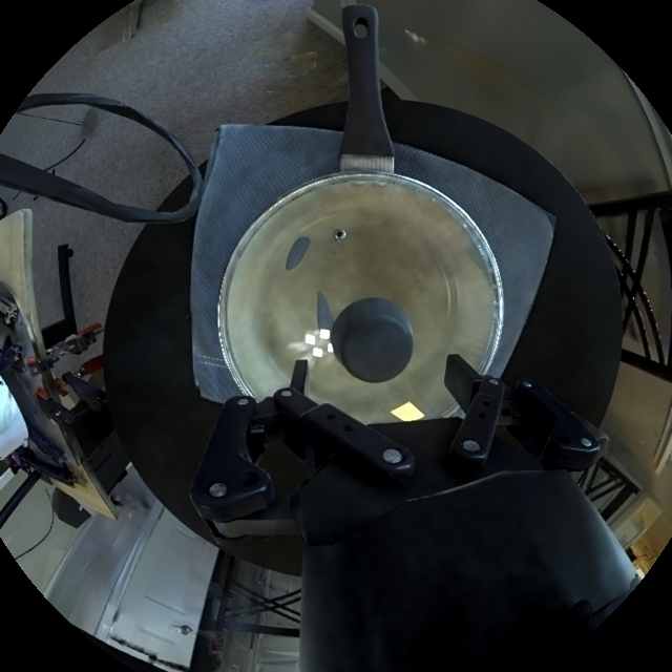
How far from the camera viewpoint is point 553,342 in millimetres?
327

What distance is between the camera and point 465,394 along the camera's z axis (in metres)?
0.131

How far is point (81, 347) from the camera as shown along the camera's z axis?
11.56 inches

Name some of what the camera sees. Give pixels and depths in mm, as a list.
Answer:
- gray pan (375,143): 186 mm
- chair (628,359): 399 mm

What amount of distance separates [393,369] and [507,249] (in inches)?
9.13

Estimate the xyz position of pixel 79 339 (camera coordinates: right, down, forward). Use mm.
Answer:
(-407, 6, 290)

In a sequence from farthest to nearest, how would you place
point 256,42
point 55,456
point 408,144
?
point 256,42 > point 55,456 > point 408,144

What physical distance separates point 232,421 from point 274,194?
9.56 inches

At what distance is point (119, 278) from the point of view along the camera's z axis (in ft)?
0.917

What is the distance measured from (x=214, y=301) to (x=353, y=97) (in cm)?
25.5

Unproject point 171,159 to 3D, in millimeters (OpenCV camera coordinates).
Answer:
(-700, -753, 824)

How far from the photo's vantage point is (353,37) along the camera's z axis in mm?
126

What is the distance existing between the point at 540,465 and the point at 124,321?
0.439m

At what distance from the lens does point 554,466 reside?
0.219 feet

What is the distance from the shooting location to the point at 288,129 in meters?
0.224

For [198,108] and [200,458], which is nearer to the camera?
[200,458]

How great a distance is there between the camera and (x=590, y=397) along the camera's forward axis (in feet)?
1.219

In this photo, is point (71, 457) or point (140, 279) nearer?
point (140, 279)
